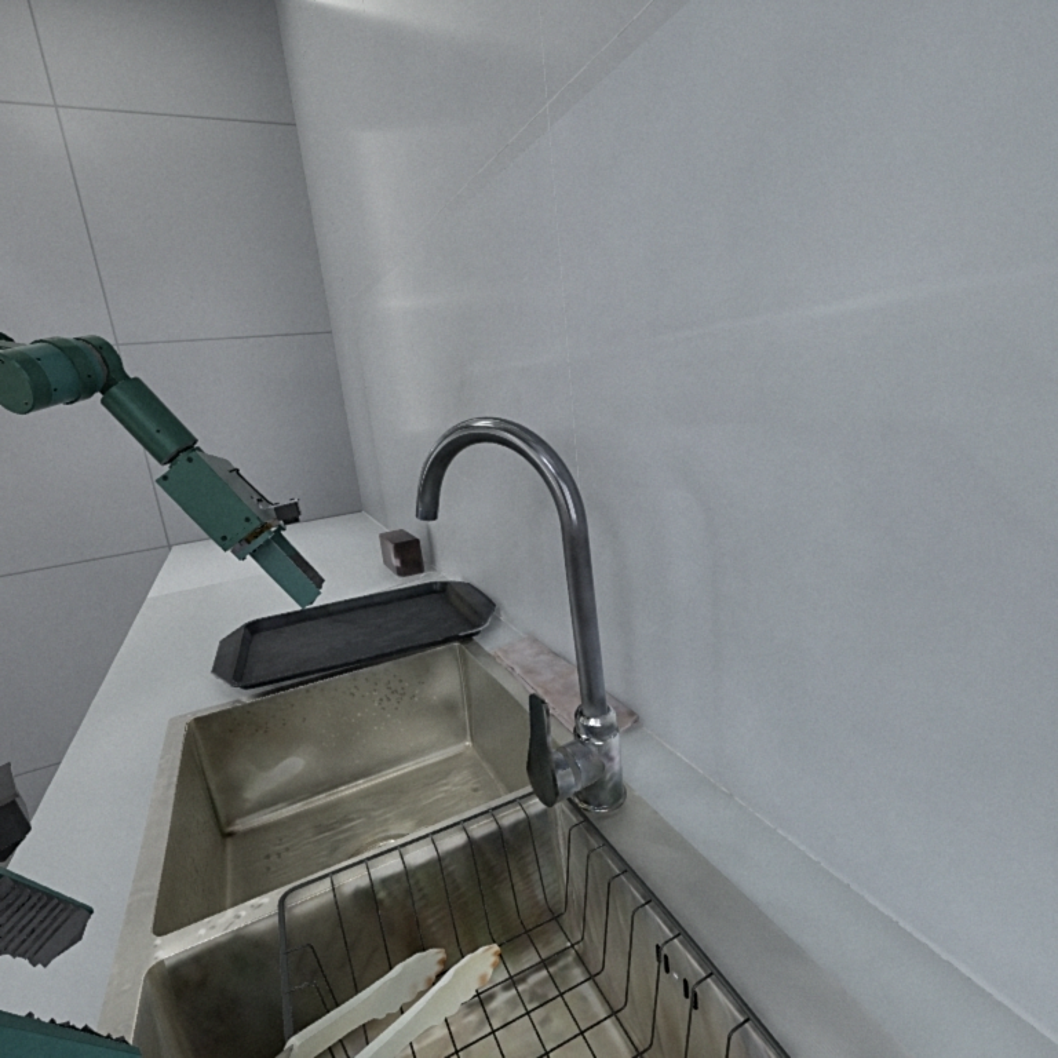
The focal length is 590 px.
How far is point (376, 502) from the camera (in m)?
1.810
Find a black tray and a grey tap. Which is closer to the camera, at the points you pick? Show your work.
Black tray: at (412, 606), depth ≈ 108.8 cm
Grey tap: at (599, 737), depth ≈ 51.7 cm
Depths: 51.7 < 108.8
Closer to the camera: grey tap
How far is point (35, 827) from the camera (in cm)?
59.0
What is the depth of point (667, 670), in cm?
58.7
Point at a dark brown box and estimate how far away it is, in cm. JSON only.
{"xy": [401, 561], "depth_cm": 126.2}
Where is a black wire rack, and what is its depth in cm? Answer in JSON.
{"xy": [714, 967], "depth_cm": 37.5}
